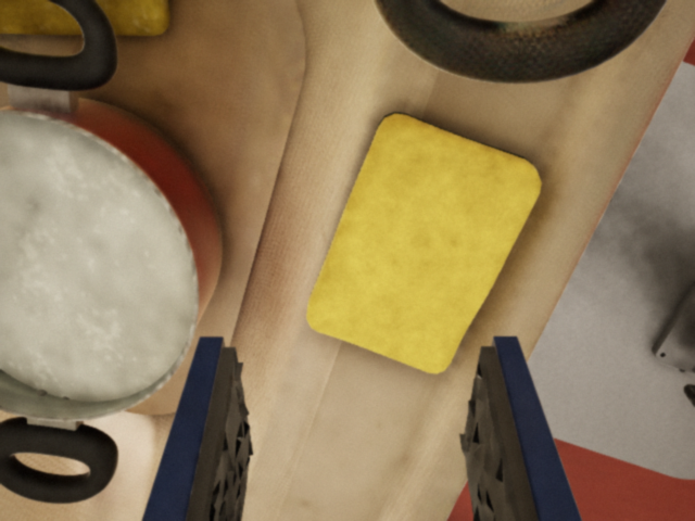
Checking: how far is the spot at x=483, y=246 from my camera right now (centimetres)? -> 26.6
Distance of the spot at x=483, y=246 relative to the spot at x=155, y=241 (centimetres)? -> 17.6
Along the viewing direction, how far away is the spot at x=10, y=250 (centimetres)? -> 36.4
